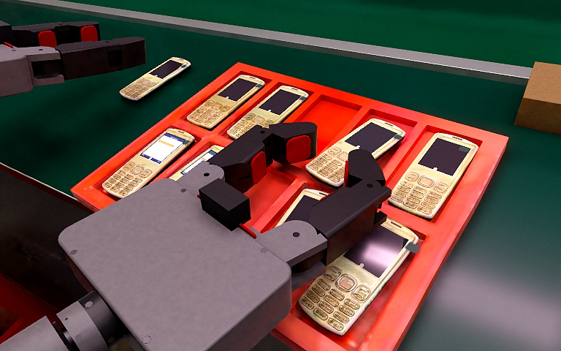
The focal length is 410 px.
Of the spot at pixel (266, 232) and the spot at pixel (329, 144), the more remote from the camera is the spot at pixel (329, 144).
Out of the spot at pixel (112, 145) and the spot at pixel (511, 242), the one further from the camera is the spot at pixel (112, 145).
The spot at pixel (136, 219) appears at a camera distance of 357 mm.
distance from the spot at pixel (50, 284) to the spot at pixel (43, 227) is roughly 298 mm
A straight line from the spot at pixel (136, 219) to the spot at pixel (511, 242) would be 367 mm long.
Relative to the camera, the spot at pixel (50, 284) sits at a depth of 1425 mm.
The real-world distance between the spot at pixel (112, 145) and the spot at pixel (266, 232) is approximately 394 mm.
The z-distance from the camera to the spot at pixel (43, 227) is 1626 mm.
